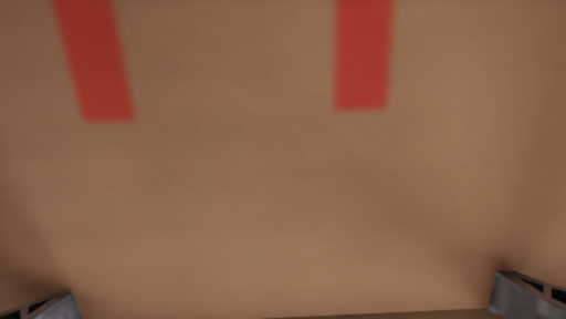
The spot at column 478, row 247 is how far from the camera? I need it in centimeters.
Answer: About 11 cm.
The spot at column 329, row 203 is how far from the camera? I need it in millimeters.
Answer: About 104 mm.
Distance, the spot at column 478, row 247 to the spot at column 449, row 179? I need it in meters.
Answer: About 0.02 m.
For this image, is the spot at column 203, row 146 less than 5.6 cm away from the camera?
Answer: Nope.
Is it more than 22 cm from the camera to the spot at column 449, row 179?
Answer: Nope.
